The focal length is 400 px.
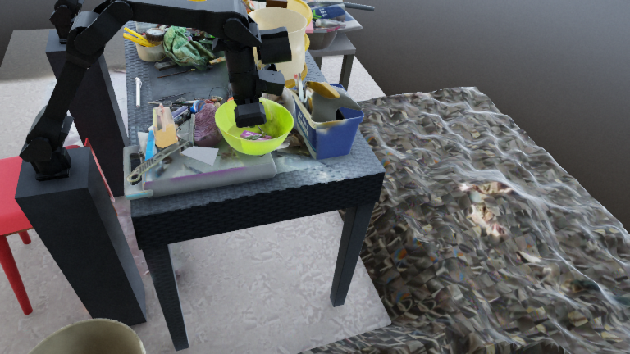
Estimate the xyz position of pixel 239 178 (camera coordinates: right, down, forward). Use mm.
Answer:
(-172, 3, 908)

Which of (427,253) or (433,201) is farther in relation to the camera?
(433,201)

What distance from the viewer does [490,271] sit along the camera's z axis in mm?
1448

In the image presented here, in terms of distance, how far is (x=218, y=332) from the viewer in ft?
4.553

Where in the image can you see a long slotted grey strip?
(159, 154)

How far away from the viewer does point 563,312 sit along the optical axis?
135.0cm

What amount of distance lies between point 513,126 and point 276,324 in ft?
5.201

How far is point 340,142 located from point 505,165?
3.893 ft

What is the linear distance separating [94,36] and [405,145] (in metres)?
1.498

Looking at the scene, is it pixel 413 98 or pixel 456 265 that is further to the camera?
pixel 413 98

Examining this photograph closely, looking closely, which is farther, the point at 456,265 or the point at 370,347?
the point at 456,265

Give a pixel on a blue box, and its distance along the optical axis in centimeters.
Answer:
(336,116), 102.3 centimeters

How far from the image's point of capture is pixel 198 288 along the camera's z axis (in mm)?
1494

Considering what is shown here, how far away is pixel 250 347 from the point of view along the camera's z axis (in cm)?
136.2

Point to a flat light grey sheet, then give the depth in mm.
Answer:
[209, 155], 891 mm

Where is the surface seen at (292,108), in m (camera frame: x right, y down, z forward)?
(-0.063, -0.191, 1.117)

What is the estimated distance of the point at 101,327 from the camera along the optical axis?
1.095 metres

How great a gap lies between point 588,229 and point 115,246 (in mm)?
1747

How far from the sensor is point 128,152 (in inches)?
36.32

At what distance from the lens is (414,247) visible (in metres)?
1.517

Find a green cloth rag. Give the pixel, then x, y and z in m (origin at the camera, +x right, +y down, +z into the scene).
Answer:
(177, 43), at (-0.426, -0.416, 1.242)
